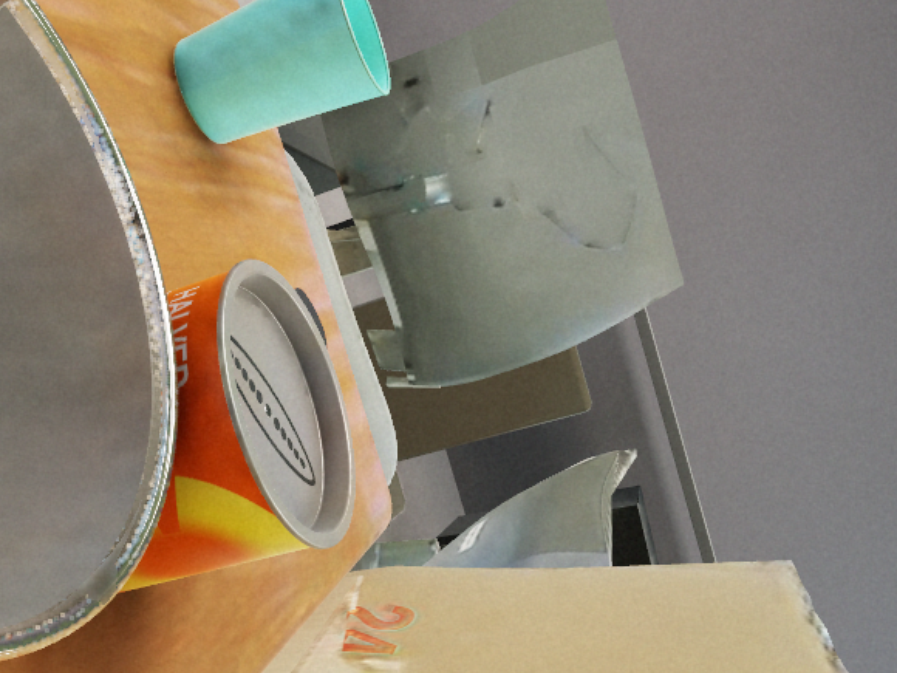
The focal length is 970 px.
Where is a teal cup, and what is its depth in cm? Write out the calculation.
Location: (234, 81)
Endpoints: (178, 85), (375, 19)
Size in pixels = sqrt((375 - 178)**2 + (85 - 19)**2) = 208 px
True size ~ 7.9 cm
Depth = focal length * true size / size in pixels = 970 * 7.9 / 208 = 36.8 cm
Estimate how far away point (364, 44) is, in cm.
36.2
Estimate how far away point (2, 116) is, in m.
0.177
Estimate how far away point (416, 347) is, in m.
1.387
